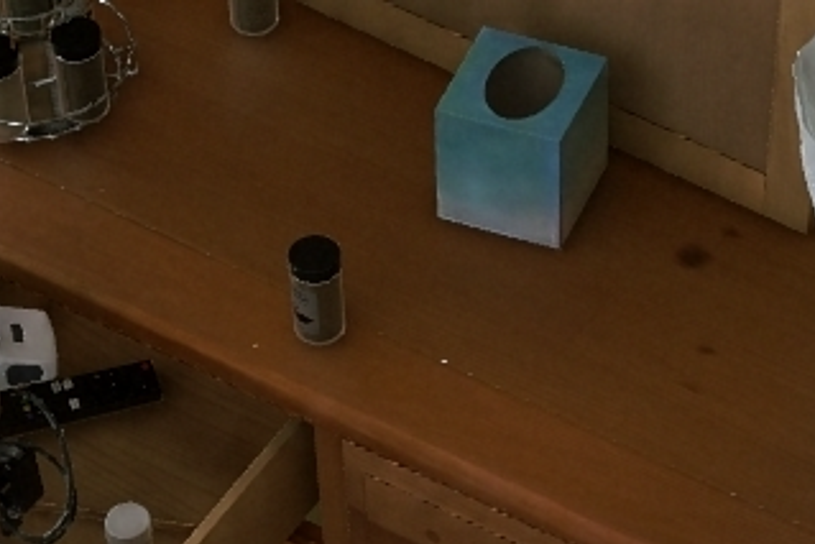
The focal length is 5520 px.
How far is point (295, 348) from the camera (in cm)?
462.0
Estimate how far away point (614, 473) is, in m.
4.518
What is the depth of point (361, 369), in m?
4.603
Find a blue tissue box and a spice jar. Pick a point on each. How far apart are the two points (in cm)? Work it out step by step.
Blue tissue box: at (525, 172), depth ≈ 463.3 cm
Spice jar: at (310, 320), depth ≈ 459.7 cm
Offset across the image ≈ 21.8 cm
Depth offset = 463.3 − 459.7 = 3.6 cm
Straight-line distance = √(offset across the image² + depth offset²) = √(21.8² + 3.6²) = 22.1 cm
